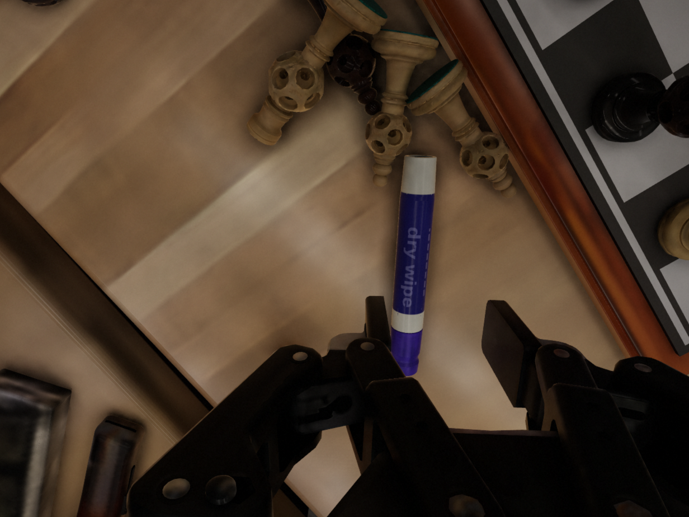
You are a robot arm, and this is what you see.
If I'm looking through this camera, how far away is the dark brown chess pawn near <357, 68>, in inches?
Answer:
7.3 in
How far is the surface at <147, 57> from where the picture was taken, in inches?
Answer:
8.2 in
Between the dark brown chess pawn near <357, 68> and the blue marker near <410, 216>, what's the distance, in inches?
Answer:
2.8 in
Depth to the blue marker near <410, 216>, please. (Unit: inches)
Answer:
8.3 in
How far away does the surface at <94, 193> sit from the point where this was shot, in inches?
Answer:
9.0 in
